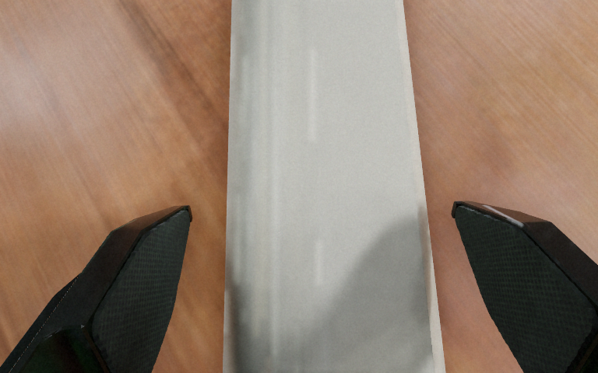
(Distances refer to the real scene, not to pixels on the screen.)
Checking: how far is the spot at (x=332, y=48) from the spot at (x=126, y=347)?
92 millimeters.
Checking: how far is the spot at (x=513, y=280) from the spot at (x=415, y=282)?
24 millimeters.
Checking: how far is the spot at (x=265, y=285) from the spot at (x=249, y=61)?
64 millimeters.
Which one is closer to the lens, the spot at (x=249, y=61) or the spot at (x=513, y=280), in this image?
The spot at (x=513, y=280).
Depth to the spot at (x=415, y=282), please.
94 millimeters.
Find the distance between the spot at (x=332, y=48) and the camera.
102 millimeters.
